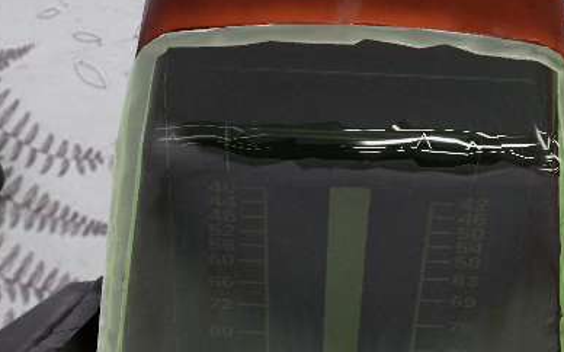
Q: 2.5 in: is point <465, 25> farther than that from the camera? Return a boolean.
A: true
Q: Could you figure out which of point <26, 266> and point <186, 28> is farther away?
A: point <26, 266>
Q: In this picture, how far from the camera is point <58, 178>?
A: 13.1 in
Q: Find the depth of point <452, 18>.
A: 3.6 in
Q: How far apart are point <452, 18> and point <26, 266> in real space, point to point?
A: 9.9 in
